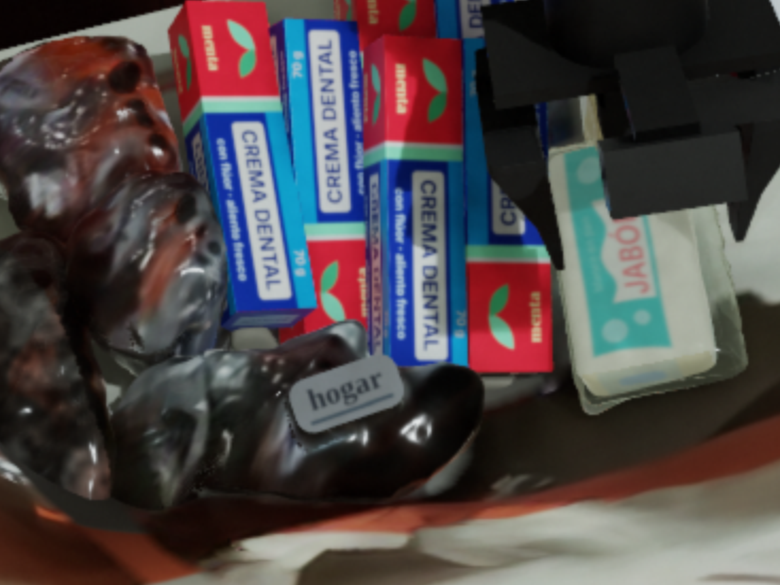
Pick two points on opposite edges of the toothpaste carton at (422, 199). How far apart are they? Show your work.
True span ~ 4.3 cm
Opposite edges: (363, 201), (462, 199)
Span in the image = sqrt((462 - 363)**2 + (201 - 199)**2) = 99 px
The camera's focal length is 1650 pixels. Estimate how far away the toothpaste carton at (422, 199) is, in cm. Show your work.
Distance from the camera = focal length * true span / span in the image = 1650 * 4.3 / 99 = 71.7 cm
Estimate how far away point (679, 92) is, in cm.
53.1
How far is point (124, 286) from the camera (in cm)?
67.7
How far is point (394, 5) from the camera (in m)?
0.727
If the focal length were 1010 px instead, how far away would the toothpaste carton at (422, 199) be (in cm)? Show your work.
Distance from the camera = focal length * true span / span in the image = 1010 * 4.3 / 99 = 43.9 cm
